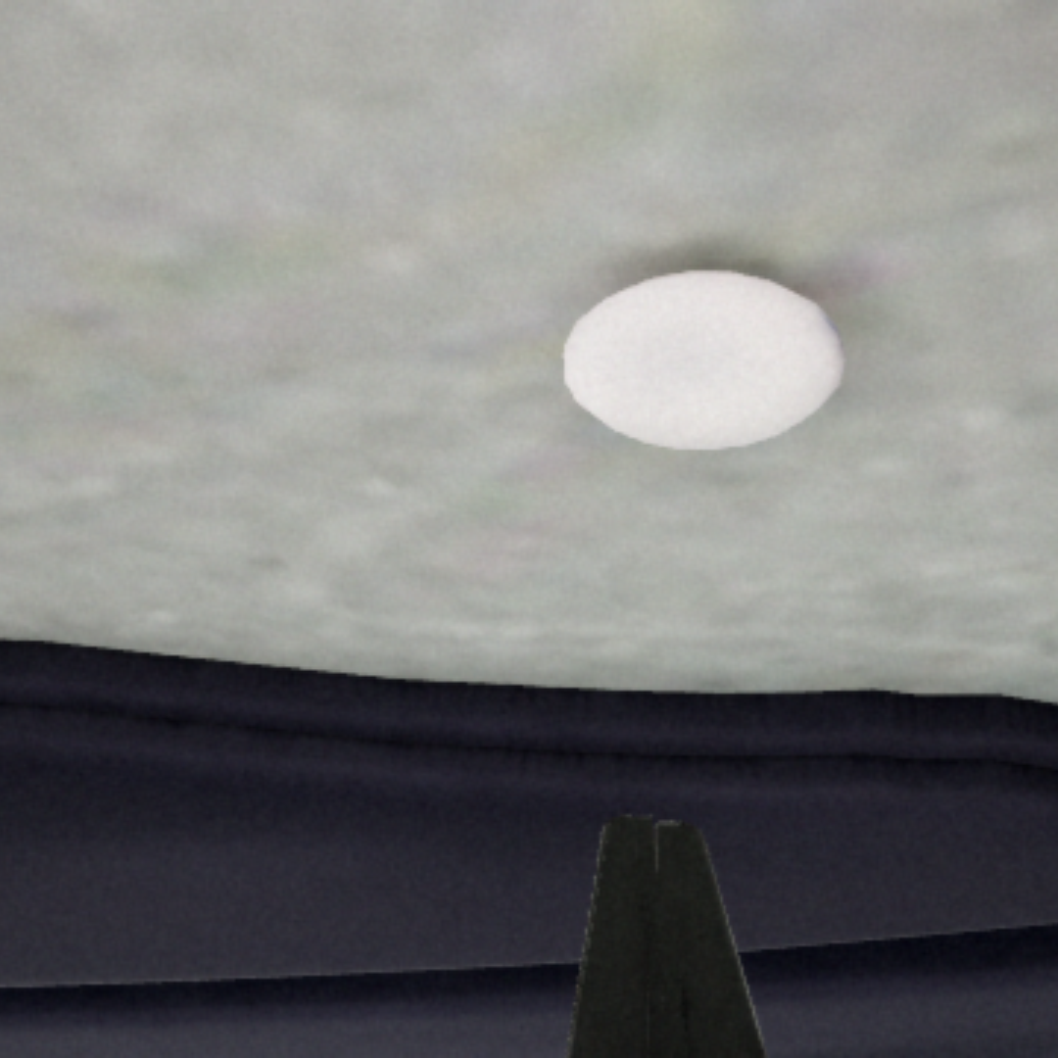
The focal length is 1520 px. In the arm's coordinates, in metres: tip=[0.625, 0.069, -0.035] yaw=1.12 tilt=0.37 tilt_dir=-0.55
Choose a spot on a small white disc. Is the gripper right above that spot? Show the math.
Small white disc: pixel (768, 357)
Spot straight below the gripper: (653, 480)
Error right in the picture ≈ 0.007 m
Error up in the picture ≈ 0.026 m
Picture right, in the arm's axes = (cos(yaw), sin(yaw)) = (cos(1.12), sin(1.12)) = (0.436, 0.900)
Picture up, in the arm's axes = (-sin(yaw), cos(yaw)) = (-0.900, 0.436)
Move = error right * picture right + error up * picture up = 0.007 * (0.436, 0.900) + 0.026 * (-0.900, 0.436) = (-0.020, 0.018) m
Target = tip + move = (0.625, 0.069) + (-0.020, 0.018) = (0.605, 0.087) m
Length of the move = sqrt((-0.020)^2 + 0.018^2) = 0.027 m
Lined up (within 0.02 m)? 0.027 >= 0.02, so no
